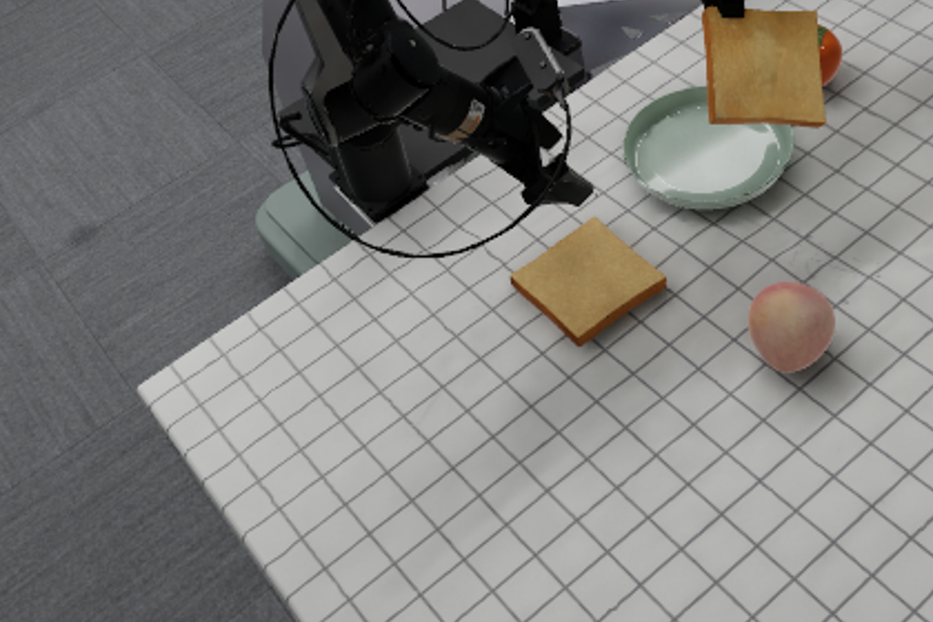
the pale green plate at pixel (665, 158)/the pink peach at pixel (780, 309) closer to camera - the pink peach
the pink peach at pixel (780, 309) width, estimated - 3.0 inches
